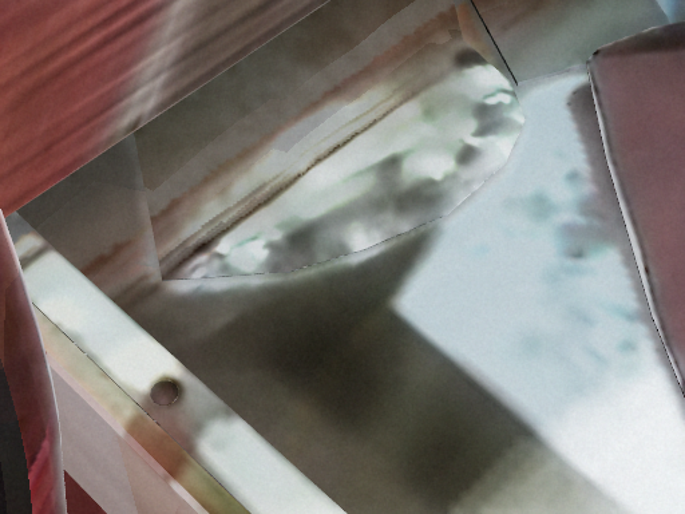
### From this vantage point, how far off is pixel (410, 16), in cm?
That's 39.7 cm.

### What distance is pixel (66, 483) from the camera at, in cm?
120.8 cm, roughly.

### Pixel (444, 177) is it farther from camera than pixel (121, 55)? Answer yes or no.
Yes.

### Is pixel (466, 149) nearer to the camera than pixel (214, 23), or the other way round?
The nearer one is pixel (214, 23).

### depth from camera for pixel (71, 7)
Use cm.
Around 27.6 cm.

